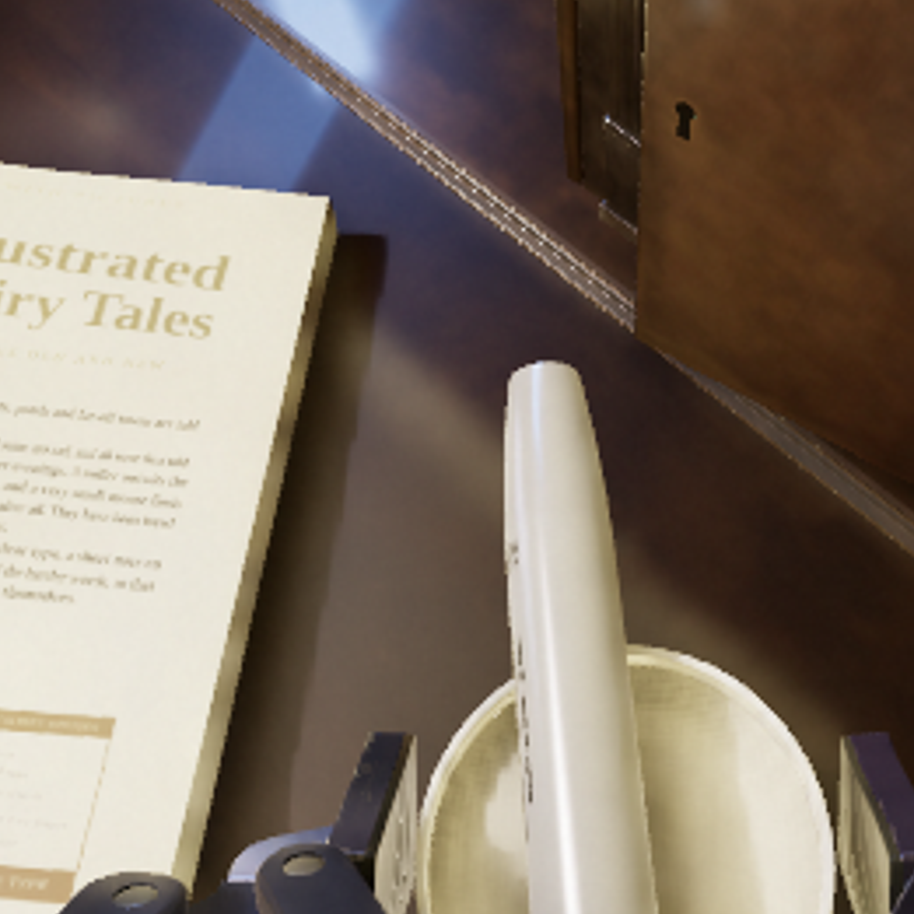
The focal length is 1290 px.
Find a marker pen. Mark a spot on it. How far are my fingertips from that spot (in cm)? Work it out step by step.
Where the fingertips would meet: pixel (626, 772), depth ~ 21.1 cm
Marker pen: pixel (572, 716), depth ~ 17.4 cm
Forward = object depth - fingertip depth = 17.4 - 21.1 = -3.7 cm
Right of the fingertips ~ -0.8 cm
Down from the fingertips ~ -2.0 cm
Straight-line distance = sqrt(forward**2 + right**2 + down**2) = sqrt((-3.7)**2 + (-0.8)**2 + (-2.0)**2) = 4.3 cm
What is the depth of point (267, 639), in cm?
32.7
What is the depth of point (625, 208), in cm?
36.6
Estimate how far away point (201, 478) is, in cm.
32.4
